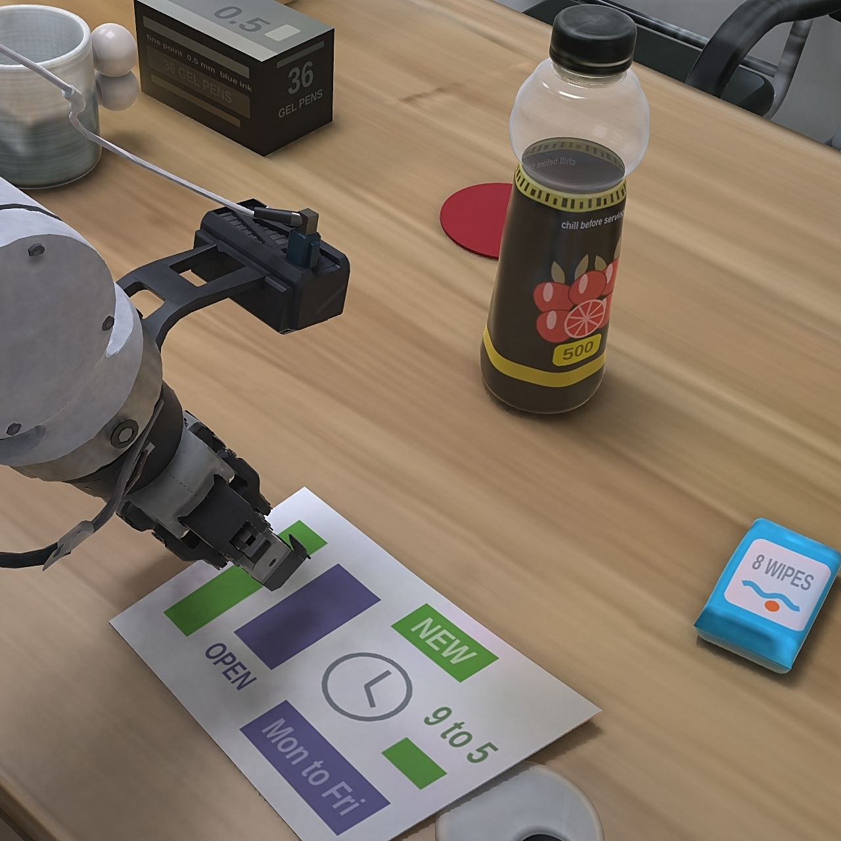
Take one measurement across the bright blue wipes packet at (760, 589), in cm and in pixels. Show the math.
True size: about 4.9 cm
Opposite edges: (723, 571), (815, 617)
Size in the image = sqrt((815 - 723)^2 + (617 - 571)^2) = 103 px
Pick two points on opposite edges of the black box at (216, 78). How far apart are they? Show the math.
True size: about 15.1 cm
Opposite edges: (140, 78), (333, 78)
Size in the image = 333 - 140 = 193 px
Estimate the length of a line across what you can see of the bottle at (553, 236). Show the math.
True size: about 6.4 cm
Opposite edges: (502, 229), (620, 246)
Size in the image = sqrt((620 - 502)^2 + (246 - 229)^2) = 119 px
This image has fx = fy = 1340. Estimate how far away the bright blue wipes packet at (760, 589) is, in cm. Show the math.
Depth = focal length * true size / size in the image = 1340 * 4.9 / 103 = 63.7 cm
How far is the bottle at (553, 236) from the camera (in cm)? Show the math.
Depth = focal length * true size / size in the image = 1340 * 6.4 / 119 = 72.1 cm
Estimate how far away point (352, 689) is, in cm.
62.9
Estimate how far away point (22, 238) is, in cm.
40.0
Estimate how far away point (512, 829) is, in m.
0.58
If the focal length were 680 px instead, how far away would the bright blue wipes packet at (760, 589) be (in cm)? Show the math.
Depth = focal length * true size / size in the image = 680 * 4.9 / 103 = 32.3 cm
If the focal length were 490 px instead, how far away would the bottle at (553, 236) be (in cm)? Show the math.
Depth = focal length * true size / size in the image = 490 * 6.4 / 119 = 26.4 cm
